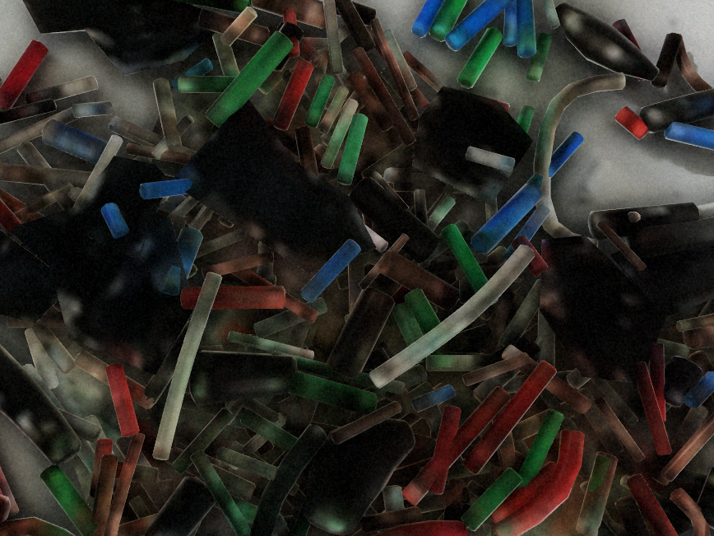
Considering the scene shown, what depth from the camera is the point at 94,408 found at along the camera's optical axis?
0.15 metres

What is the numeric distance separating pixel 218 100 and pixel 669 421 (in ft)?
0.37

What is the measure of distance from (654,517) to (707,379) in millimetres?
28

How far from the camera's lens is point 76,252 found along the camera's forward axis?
0.14 m

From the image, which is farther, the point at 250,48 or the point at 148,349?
the point at 250,48

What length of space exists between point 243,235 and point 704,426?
9.4 cm

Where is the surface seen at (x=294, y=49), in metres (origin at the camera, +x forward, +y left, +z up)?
(0.153, 0.013, 0.045)

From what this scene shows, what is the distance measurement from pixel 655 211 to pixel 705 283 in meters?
0.02

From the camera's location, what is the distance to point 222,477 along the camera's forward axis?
0.14 m

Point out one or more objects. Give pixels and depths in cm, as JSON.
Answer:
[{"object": "red wire scrap", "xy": [444, 416], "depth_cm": 13.7}]

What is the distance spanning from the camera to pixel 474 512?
5.23 inches

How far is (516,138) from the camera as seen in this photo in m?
0.15

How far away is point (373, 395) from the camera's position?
139mm

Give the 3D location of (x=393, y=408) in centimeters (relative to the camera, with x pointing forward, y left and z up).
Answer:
(13.7, -0.7, -2.6)

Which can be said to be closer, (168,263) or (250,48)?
(168,263)

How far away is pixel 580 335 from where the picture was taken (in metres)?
0.14

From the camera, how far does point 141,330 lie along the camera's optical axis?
139 mm
